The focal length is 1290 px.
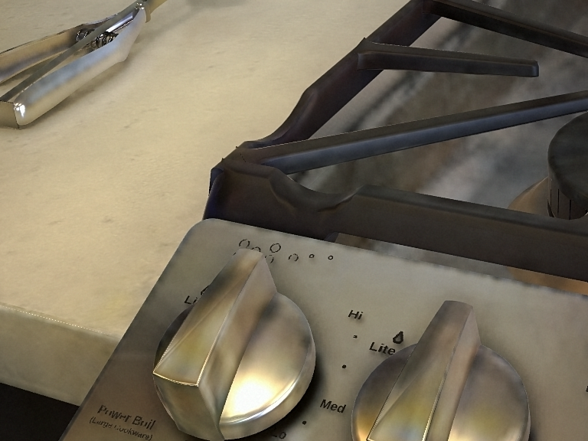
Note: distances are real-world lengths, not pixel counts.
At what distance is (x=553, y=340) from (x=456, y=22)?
11.64 inches

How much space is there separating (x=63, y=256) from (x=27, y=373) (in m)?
0.049

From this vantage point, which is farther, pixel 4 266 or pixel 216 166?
pixel 4 266

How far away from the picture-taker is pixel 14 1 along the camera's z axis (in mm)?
784

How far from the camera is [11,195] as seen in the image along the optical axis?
0.560m

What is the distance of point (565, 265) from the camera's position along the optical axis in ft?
1.327

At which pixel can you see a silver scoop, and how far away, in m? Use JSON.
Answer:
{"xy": [40, 97], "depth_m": 0.621}

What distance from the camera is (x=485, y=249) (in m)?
0.416

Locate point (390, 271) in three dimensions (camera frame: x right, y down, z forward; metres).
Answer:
(0.032, 0.017, 0.420)

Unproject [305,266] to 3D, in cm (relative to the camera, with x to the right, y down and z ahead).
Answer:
(0.4, 1.5, 43.0)

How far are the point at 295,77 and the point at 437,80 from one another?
3.09 inches

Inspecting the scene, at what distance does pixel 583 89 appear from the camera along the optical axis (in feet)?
2.228

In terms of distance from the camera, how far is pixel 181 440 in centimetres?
39.5

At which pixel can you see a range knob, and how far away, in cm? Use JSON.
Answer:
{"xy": [243, 361], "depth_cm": 39.0}

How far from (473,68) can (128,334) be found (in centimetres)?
19.7

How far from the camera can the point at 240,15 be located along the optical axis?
733 millimetres

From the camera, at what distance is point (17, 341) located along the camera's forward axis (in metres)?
0.486

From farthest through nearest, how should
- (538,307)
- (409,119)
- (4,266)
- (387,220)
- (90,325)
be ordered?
(409,119) → (4,266) → (90,325) → (387,220) → (538,307)

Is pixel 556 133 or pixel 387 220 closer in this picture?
pixel 387 220
